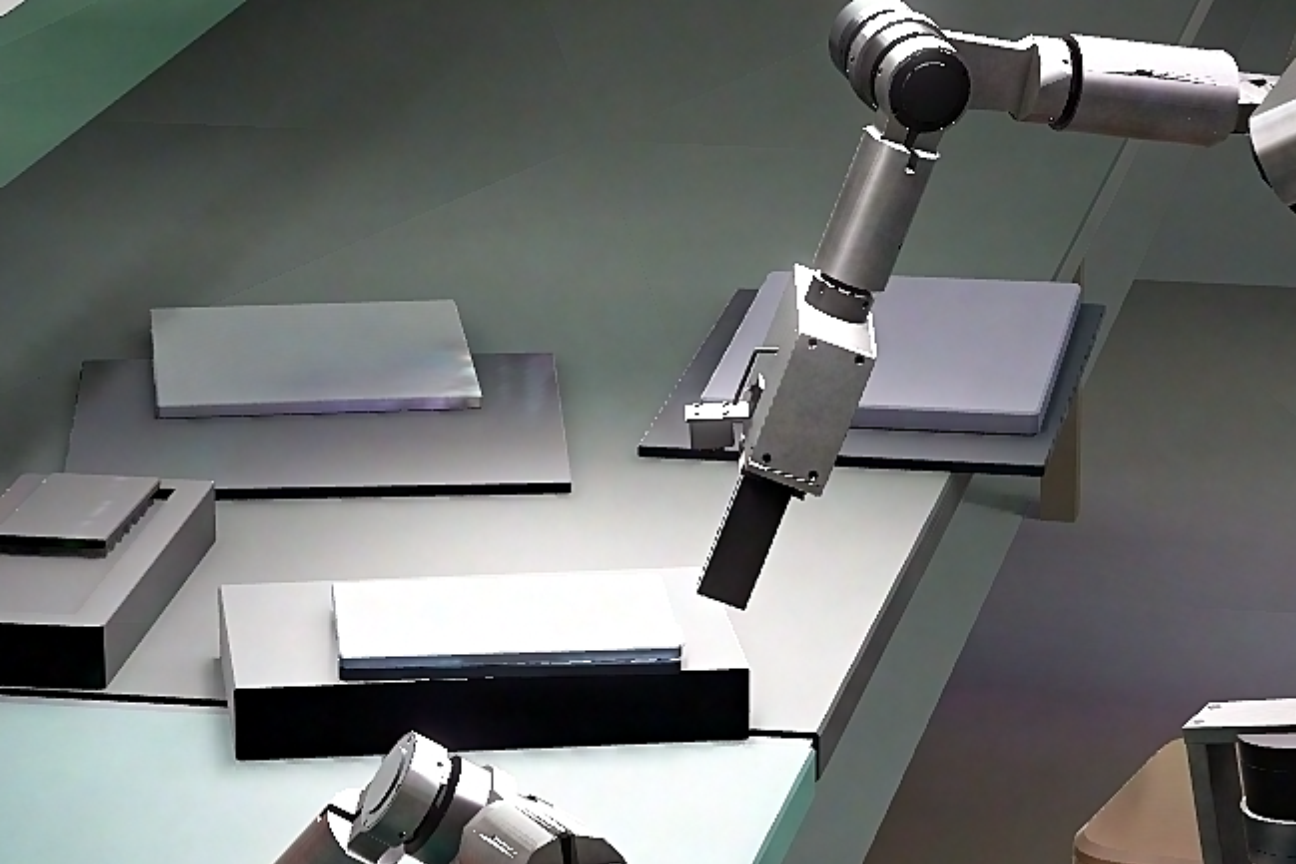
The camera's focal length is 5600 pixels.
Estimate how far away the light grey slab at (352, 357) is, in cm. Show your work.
Actual size: about 22.8 cm
Endpoints: (154, 363), (469, 354)
Size in pixels = sqrt((469 - 154)^2 + (363 - 354)^2) = 315 px
Distance from the camera = focal length * actual size / size in pixels = 5600 * 22.8 / 315 = 405.3 cm
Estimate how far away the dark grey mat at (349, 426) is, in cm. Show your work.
Actual size: about 34.3 cm
Endpoints: (72, 431), (562, 423)
Size in pixels = sqrt((562 - 72)^2 + (431 - 423)^2) = 490 px
Distance from the camera = focal length * actual size / size in pixels = 5600 * 34.3 / 490 = 392.0 cm
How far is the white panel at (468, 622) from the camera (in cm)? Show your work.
Actual size: about 20.1 cm
Endpoints: (335, 626), (672, 616)
Size in pixels = sqrt((672 - 335)^2 + (626 - 616)^2) = 337 px
Distance from the camera = focal length * actual size / size in pixels = 5600 * 20.1 / 337 = 334.0 cm
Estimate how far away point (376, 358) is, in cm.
406.9
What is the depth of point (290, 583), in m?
3.467
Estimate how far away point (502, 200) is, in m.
4.601
